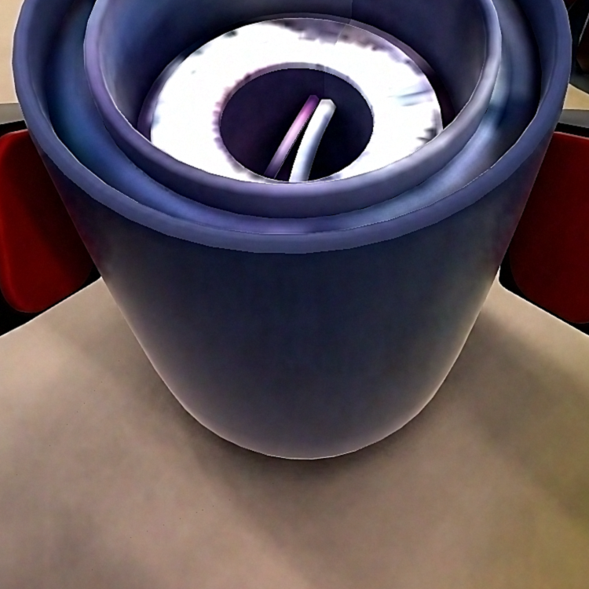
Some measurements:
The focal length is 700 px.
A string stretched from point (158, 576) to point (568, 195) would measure one hundred thirty-nine millimetres.
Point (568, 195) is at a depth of one hundred thirty millimetres.
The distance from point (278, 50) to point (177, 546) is one hundred twenty-nine millimetres.
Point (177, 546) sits one hundred eighty-eight millimetres from the camera.
